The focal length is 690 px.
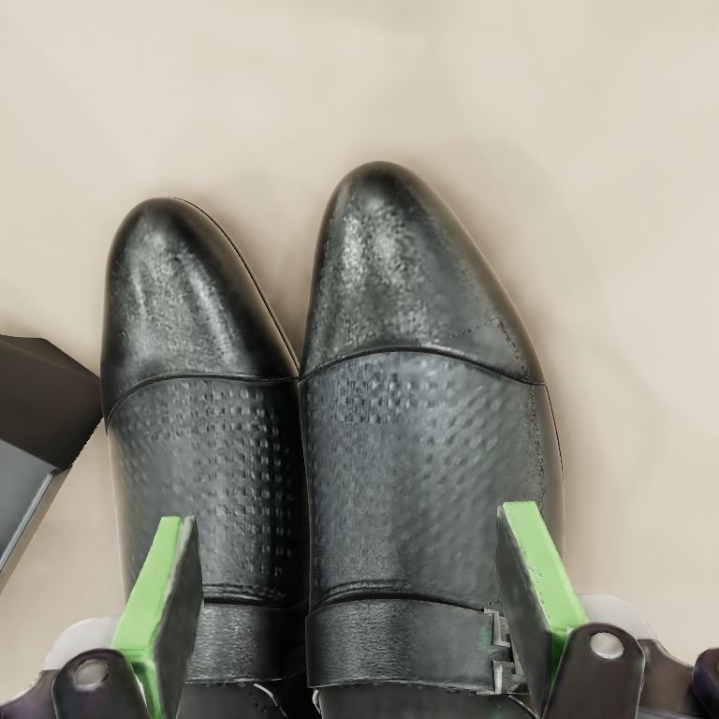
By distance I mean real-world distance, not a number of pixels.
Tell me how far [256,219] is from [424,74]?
0.272 feet

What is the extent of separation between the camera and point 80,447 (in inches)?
10.03

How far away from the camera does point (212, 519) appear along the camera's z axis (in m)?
0.22

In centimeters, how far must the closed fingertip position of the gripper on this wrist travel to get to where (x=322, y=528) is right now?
6.1

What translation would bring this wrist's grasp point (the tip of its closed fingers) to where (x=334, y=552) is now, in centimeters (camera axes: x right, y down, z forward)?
(-0.5, 2.0, 5.2)

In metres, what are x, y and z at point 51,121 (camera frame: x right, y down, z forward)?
(-0.126, -0.097, 0.281)

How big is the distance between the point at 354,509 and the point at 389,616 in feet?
0.11

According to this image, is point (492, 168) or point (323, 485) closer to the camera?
point (323, 485)

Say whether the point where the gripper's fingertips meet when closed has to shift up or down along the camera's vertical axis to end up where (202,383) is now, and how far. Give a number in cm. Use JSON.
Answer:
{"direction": "up", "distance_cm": 3.1}

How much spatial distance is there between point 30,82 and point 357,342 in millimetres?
179

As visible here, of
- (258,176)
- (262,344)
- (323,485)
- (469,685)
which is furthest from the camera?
(258,176)

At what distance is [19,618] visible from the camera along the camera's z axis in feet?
1.09

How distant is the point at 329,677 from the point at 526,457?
94mm

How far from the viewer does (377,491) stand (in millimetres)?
214

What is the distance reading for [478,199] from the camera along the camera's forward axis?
0.835 feet

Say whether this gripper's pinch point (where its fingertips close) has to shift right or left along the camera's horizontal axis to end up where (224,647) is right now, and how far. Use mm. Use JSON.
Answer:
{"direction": "left", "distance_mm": 38}

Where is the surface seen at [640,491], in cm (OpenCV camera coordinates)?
(10.7, 5.0, 26.3)

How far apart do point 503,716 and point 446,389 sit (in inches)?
3.82

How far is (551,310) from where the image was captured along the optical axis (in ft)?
0.84

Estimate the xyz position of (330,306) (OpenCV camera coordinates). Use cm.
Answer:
(-0.9, -1.8, 22.9)

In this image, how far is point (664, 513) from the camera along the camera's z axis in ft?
0.86

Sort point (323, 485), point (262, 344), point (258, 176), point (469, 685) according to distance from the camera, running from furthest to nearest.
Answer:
point (258, 176), point (262, 344), point (323, 485), point (469, 685)

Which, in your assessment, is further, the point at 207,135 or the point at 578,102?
the point at 207,135

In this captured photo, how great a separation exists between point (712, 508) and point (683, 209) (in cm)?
11.2

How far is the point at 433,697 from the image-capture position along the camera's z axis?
0.19m

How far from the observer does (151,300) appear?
0.784ft

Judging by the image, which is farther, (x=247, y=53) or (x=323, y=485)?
(x=247, y=53)
